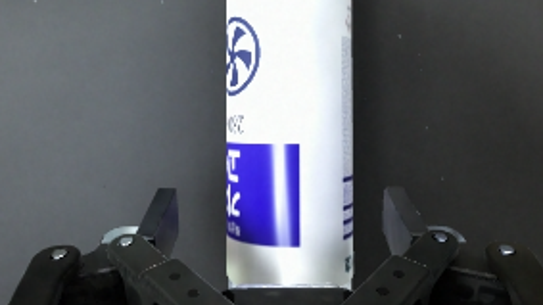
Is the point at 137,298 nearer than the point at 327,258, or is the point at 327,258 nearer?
the point at 137,298

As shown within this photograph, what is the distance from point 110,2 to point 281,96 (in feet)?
0.404

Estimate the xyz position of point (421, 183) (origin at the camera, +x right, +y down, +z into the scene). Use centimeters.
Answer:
(8.2, 1.6, 26.7)

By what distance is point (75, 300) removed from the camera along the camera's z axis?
0.152m

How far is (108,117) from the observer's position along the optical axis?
0.866 ft

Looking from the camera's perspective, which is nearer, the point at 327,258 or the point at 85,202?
the point at 327,258

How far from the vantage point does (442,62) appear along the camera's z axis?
10.35 inches

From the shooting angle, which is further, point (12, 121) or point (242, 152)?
point (12, 121)

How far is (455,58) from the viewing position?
0.862 feet

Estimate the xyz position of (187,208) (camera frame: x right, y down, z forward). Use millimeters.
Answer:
(-46, 30, 267)

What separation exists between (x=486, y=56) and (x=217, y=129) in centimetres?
15.3

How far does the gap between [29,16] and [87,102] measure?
5.7 cm

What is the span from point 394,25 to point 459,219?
112 mm

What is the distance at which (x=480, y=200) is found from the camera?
268 mm

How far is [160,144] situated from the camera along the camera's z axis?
0.869ft

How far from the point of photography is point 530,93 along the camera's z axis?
0.264 meters

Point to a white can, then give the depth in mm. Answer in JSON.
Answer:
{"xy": [279, 133], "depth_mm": 205}

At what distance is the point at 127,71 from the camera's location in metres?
0.262
